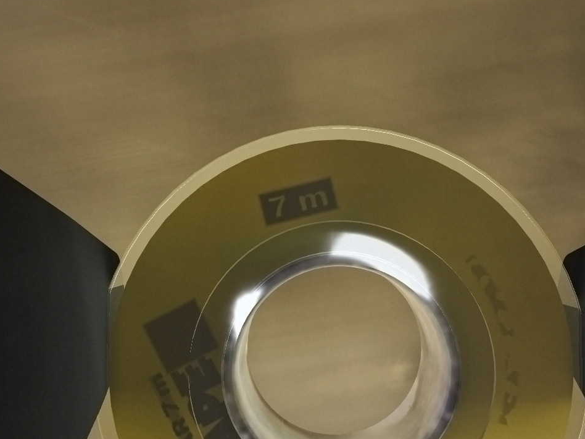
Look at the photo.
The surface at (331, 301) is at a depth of 0.171 m.
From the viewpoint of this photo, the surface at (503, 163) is 0.171 m away.
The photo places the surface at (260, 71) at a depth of 0.171 m.
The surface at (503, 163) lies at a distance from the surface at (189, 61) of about 0.083 m.
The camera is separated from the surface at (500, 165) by 0.171 m.
